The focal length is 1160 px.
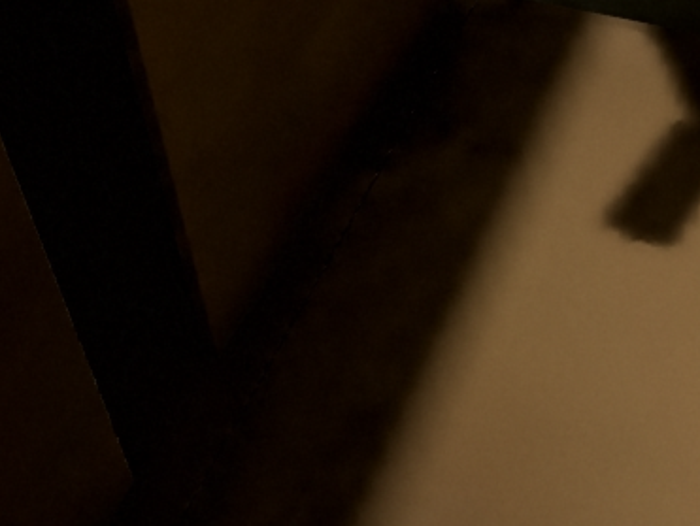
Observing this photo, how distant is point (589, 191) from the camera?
0.802 ft

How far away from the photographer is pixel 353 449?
0.205 metres

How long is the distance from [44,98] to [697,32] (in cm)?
16.0

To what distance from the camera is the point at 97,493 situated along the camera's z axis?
0.623 feet

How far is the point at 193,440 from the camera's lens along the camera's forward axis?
8.22 inches

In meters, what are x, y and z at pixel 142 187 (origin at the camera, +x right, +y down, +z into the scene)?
(-0.044, -0.016, 0.253)

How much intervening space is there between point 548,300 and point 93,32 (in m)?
0.138

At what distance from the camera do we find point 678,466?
7.79 inches

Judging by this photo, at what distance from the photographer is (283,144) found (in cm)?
22.1

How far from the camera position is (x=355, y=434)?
20.7 cm

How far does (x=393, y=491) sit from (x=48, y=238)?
0.094 metres

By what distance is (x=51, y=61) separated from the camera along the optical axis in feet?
0.936

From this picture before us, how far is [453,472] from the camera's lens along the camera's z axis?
200 mm

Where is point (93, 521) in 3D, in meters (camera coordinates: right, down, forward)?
(-0.041, 0.041, 0.191)

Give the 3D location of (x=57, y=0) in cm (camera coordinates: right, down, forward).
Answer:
(-7.4, -6.7, 30.2)

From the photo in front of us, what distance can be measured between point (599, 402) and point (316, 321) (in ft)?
0.183
